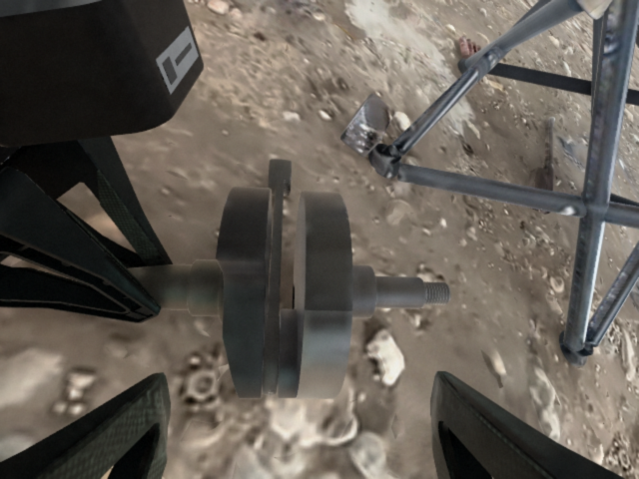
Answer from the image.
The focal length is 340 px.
farthest of the folding camp stool @ (613, 41) and the metal crankshaft @ (281, 358): The folding camp stool
farthest of point (611, 155) and point (272, 352): Point (611, 155)
point (249, 234) camera depth: 12.4 centimetres
depth margin point (95, 305) over point (146, 443): 5.9 centimetres
point (191, 59) depth: 8.6 centimetres
camera-to-point (145, 443) distance: 8.1 centimetres
point-to-point distance the metal crankshaft @ (281, 358)–the folding camp stool @ (613, 41): 24.5 centimetres
